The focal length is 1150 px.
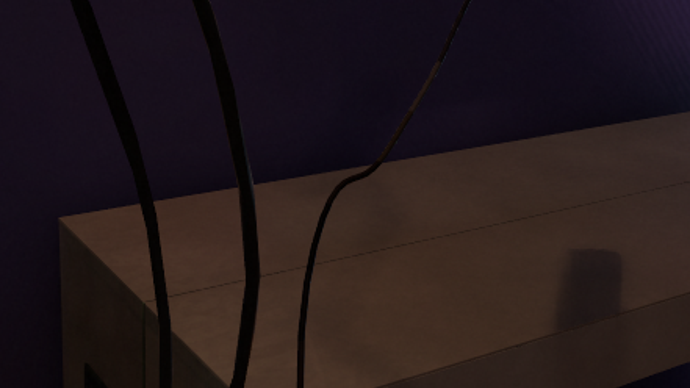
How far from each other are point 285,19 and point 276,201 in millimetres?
207

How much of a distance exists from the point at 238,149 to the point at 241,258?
752 millimetres

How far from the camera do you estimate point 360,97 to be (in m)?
1.407

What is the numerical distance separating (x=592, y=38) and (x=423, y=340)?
2.468 feet

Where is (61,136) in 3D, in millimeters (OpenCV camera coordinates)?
(-290, -60, 1204)

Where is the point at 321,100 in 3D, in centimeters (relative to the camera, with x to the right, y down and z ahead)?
(-2.7, -11.1, 137.5)

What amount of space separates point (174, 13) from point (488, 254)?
0.418 metres

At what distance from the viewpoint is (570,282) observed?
1.125 meters

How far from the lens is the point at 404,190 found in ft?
4.405

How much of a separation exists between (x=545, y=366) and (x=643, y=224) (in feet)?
1.027

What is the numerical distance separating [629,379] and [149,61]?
1.938ft

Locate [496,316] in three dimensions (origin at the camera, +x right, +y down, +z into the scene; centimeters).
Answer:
(13.8, 11.1, 104.9)

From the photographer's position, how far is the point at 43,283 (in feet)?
4.094

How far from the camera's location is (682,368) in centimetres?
200.5

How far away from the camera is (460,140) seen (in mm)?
1525

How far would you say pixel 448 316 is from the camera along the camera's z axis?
41.13 inches

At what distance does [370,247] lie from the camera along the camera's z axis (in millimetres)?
1181

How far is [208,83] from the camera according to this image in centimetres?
128.0
